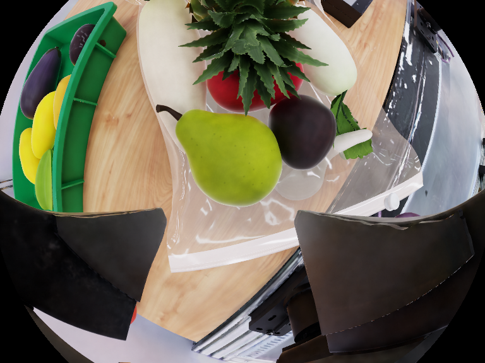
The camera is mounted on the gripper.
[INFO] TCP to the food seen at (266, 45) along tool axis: 24 mm
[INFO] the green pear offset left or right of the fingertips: 6 mm right
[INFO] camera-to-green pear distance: 99 mm
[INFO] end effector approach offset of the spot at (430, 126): 109 mm
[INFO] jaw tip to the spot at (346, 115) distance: 146 mm
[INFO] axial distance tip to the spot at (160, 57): 71 mm
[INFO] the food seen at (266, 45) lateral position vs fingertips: 20 mm right
